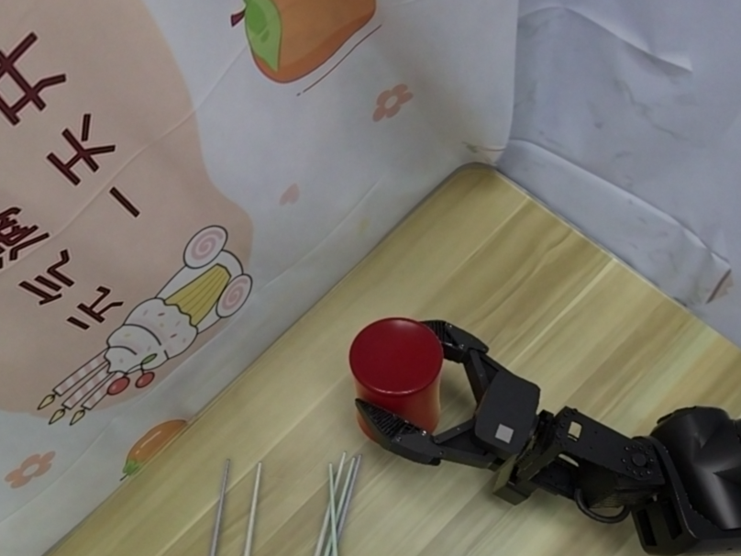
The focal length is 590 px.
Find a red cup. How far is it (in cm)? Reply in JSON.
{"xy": [413, 356], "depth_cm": 56.2}
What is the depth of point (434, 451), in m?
0.544
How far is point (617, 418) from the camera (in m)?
0.732
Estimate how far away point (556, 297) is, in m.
0.792
